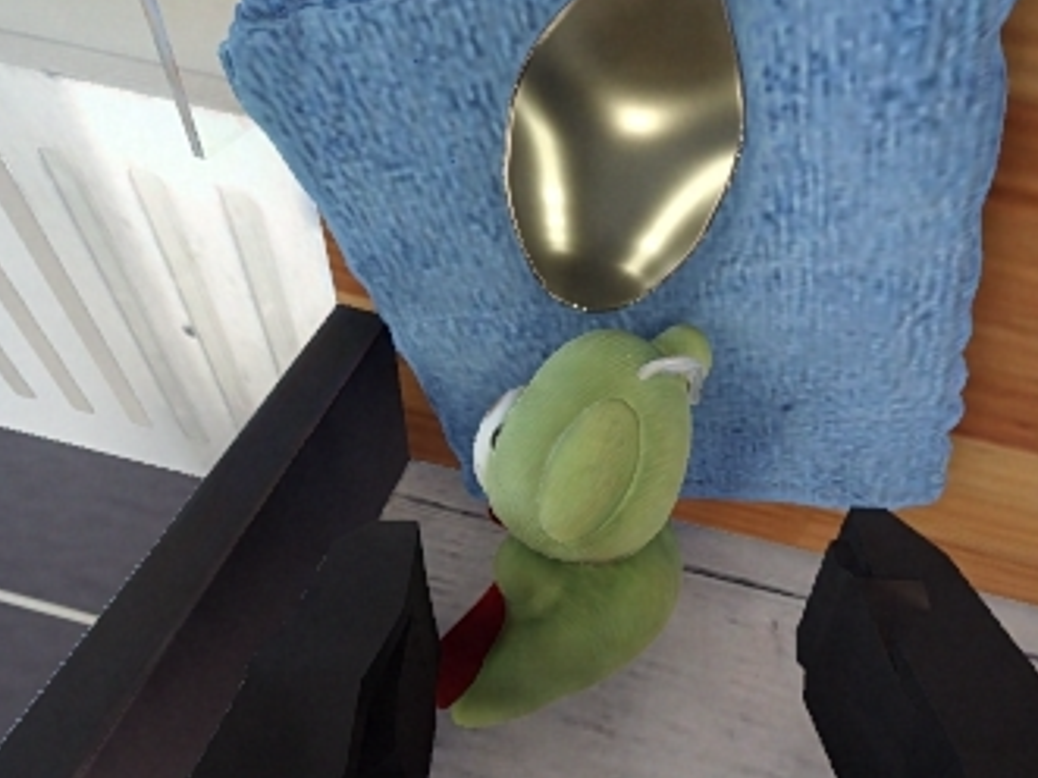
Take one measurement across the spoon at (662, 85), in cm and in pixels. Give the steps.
Physical size ≈ 3.0 cm
Endpoints: (520, 69), (746, 95)
Apparent size = √((746 − 520)² + (95 − 69)²) = 227 px
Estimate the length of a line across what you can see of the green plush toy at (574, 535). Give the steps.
Physical size ≈ 6.0 cm
Endpoints: (544, 705), (611, 329)
Apparent size = √((611 − 544)² + (705 − 329)²) = 382 px
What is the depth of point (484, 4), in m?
0.08
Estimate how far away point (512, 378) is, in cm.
13.1
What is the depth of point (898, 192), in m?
0.09
